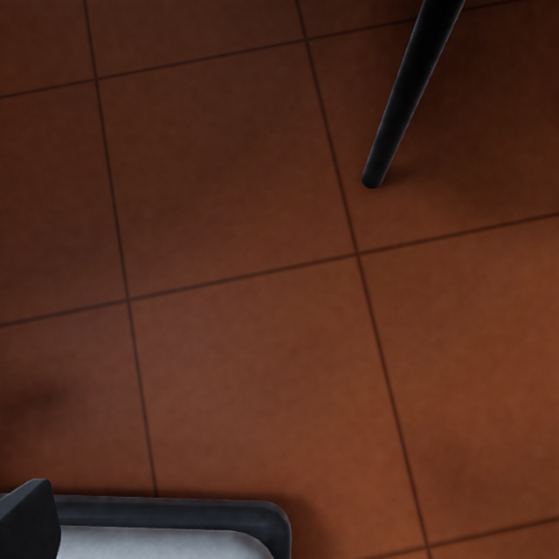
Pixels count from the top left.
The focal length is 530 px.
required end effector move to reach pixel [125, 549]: Left 115 mm / down 249 mm / forward 200 mm.
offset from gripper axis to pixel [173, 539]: Left 83 mm / down 253 mm.
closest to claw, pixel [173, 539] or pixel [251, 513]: Pixel [173, 539].
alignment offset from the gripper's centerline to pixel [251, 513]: Left 30 mm / down 287 mm.
